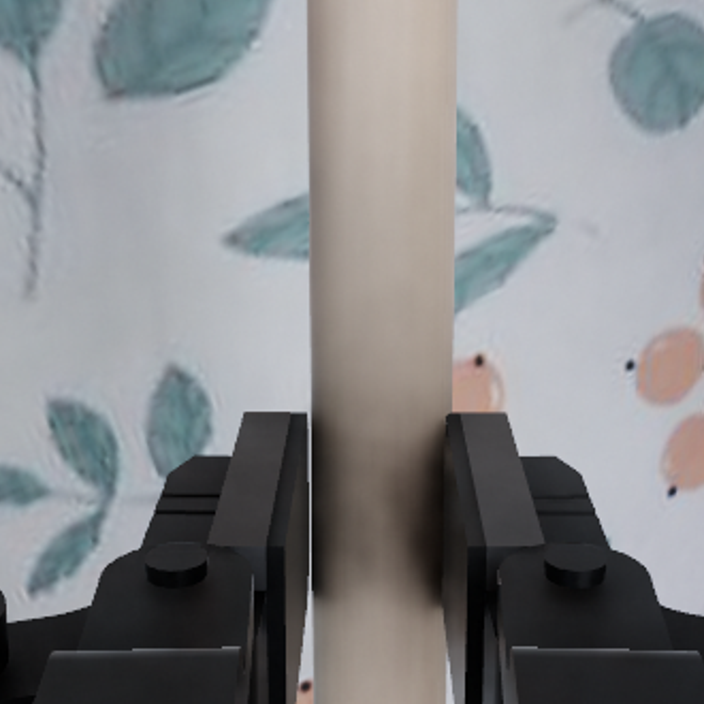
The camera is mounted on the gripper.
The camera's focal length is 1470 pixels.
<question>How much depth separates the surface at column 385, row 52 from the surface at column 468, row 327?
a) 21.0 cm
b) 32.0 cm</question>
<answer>a</answer>
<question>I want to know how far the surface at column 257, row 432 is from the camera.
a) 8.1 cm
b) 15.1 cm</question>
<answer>b</answer>
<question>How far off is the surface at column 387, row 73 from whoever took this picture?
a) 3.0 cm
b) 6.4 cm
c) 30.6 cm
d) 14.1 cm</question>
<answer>d</answer>
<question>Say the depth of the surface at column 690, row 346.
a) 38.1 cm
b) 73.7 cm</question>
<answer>a</answer>
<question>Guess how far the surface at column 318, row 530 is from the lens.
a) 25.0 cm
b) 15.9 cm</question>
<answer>b</answer>
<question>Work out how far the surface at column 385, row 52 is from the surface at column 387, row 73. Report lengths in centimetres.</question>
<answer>0.2 cm.</answer>
